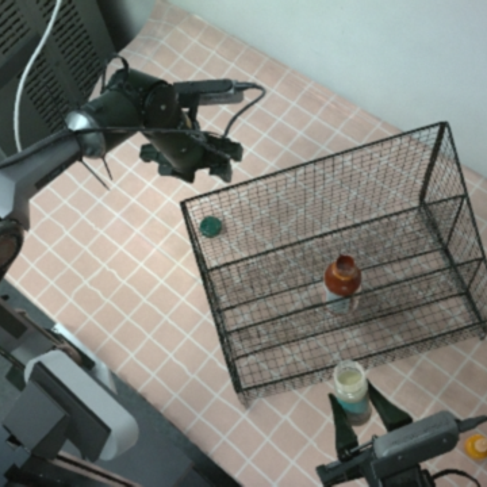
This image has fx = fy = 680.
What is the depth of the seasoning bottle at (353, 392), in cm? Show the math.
Actual span ≈ 3.5 cm
Edge pixels: (335, 395), (367, 390)
Span in the image = √((367 − 335)² + (395 − 390)²) = 32 px
Depth = focal length × actual span ÷ span in the image = 680 × 3.5 ÷ 32 = 74.4 cm
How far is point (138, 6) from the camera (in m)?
1.433
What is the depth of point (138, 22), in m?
1.494
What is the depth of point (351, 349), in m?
0.989
